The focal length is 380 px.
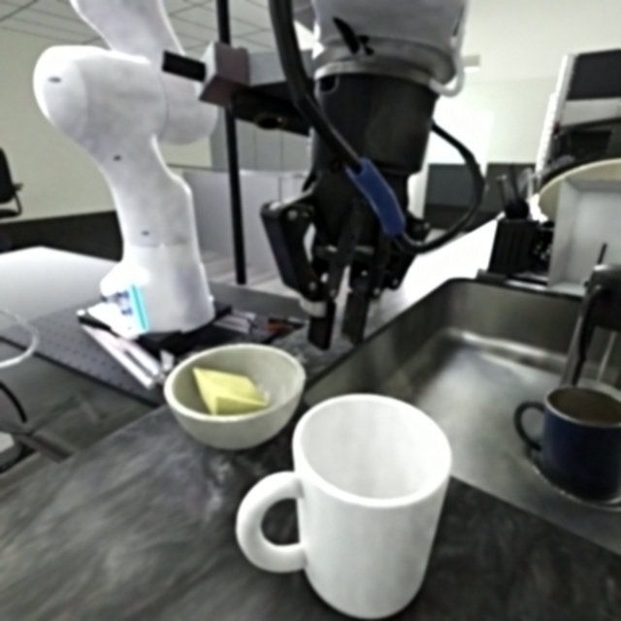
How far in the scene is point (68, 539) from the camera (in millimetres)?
239

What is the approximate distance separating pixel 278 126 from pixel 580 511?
1.688 ft

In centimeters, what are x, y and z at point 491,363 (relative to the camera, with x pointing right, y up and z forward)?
(34.8, -10.2, 72.1)

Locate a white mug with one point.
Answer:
[349,472]

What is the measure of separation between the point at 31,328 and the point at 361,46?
38.5 cm

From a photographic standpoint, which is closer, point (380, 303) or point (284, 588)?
point (284, 588)

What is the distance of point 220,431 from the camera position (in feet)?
0.887

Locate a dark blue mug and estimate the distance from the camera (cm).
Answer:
(581, 452), 43.6 cm

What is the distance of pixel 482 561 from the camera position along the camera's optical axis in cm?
22.8

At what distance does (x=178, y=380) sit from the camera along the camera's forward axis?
32.1 cm

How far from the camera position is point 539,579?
0.218m

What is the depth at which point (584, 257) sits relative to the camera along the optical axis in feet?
2.088

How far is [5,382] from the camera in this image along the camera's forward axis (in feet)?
1.857

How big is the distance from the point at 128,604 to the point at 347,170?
0.251 meters

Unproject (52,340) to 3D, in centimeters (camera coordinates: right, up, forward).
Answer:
(-45.8, -5.3, 66.6)

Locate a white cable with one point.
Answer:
(33, 349)

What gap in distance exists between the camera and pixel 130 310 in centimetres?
60.2

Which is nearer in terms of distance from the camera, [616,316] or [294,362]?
[294,362]

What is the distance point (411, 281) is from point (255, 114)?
1.717 feet

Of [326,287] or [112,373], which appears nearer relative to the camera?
[326,287]
